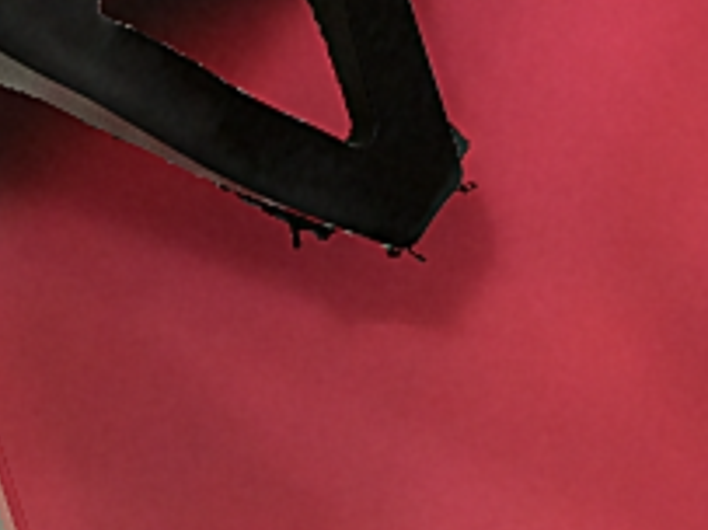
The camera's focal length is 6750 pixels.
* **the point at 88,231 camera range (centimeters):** 88.0
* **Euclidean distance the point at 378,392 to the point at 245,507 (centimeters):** 2.3
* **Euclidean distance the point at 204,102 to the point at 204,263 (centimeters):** 7.8
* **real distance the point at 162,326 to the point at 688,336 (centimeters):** 6.9
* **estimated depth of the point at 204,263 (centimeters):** 88.1
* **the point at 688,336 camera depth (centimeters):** 88.6
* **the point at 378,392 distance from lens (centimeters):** 88.1
